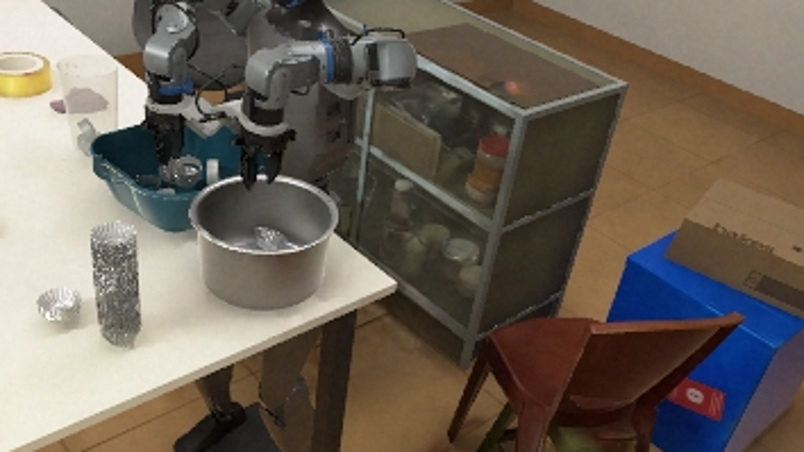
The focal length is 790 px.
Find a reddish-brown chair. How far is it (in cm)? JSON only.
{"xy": [614, 378], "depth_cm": 156.9}
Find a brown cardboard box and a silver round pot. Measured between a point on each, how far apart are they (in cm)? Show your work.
Brown cardboard box: pixel (768, 260), depth ~ 189.1 cm
Silver round pot: pixel (216, 223), depth ~ 123.4 cm
Gap in the image plane ~ 116.3 cm
Depth gap = 189.1 - 123.4 = 65.7 cm
Distance = sqrt(gap in the image plane**2 + depth gap**2) = sqrt(116.3**2 + 65.7**2) = 133.6 cm
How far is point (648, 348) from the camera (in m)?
1.490
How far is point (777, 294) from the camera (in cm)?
191.4
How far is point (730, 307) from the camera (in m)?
1.906
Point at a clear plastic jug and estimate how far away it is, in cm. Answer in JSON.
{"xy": [91, 112], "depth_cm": 136.5}
